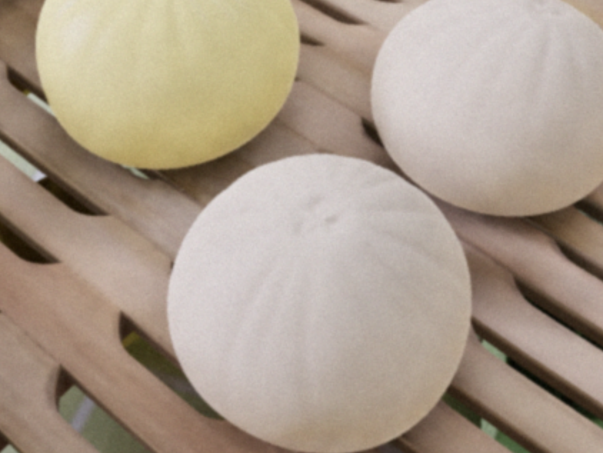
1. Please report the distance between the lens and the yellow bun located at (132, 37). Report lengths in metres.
0.164 metres
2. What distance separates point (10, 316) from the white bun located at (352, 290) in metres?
0.071 metres
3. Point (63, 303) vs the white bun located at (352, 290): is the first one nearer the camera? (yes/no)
no
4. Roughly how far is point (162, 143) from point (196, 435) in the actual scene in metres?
0.055 metres
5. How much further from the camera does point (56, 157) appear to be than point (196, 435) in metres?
0.037 metres
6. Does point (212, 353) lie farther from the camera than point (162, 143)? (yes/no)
no
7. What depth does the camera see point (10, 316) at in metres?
0.166 metres
